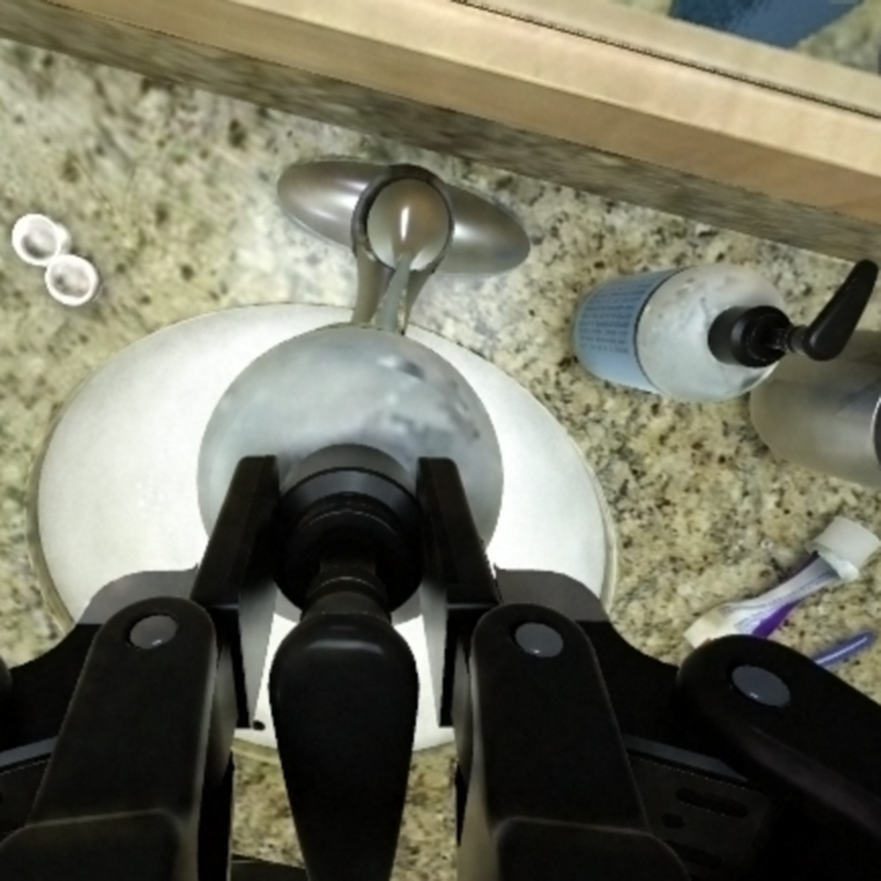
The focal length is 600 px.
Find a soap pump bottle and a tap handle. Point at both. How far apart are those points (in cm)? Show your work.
Soap pump bottle: pixel (680, 308), depth ≈ 27.4 cm
Tap handle: pixel (415, 213), depth ≈ 29.5 cm
Offset across the image ≈ 13.0 cm
Depth offset = 29.5 − 27.4 = 2.1 cm
Straight-line distance = √(offset across the image² + depth offset²) = √(13.0² + 2.1²) = 13.2 cm
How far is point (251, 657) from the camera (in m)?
0.08
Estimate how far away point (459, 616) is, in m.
0.07
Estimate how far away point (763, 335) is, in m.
0.25
